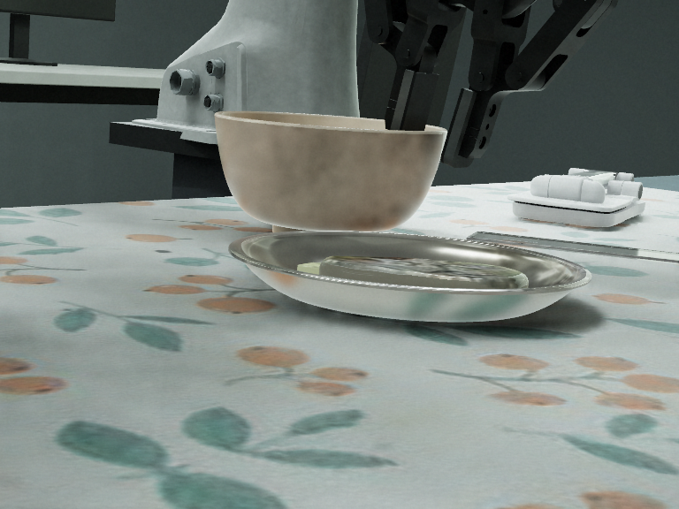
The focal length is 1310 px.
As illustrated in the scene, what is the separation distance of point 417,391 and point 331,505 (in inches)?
4.08

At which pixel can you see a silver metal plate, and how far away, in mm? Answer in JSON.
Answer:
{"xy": [472, 306], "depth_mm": 460}

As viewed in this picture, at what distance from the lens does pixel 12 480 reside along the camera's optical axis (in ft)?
0.905

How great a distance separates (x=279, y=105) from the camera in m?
1.112

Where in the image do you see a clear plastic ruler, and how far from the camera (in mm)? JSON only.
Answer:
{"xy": [614, 253], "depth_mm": 677}

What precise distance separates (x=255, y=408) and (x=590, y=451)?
8.7cm

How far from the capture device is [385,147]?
2.043 ft

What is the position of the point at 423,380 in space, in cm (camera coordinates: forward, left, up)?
(38.8, -2.5, -3.7)

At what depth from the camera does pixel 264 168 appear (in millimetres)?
630

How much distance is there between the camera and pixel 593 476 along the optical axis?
1.009 ft

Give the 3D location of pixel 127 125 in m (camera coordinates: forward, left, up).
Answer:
(1.190, 0.192, 0.117)

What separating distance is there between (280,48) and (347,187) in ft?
1.670

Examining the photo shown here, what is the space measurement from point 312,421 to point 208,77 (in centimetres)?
84.6

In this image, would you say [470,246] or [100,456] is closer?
[100,456]

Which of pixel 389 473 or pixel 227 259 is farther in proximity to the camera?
pixel 227 259

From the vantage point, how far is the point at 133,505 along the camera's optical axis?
0.874ft

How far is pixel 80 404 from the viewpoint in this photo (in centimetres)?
33.7

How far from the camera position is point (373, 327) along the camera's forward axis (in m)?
0.460

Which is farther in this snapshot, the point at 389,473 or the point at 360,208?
the point at 360,208
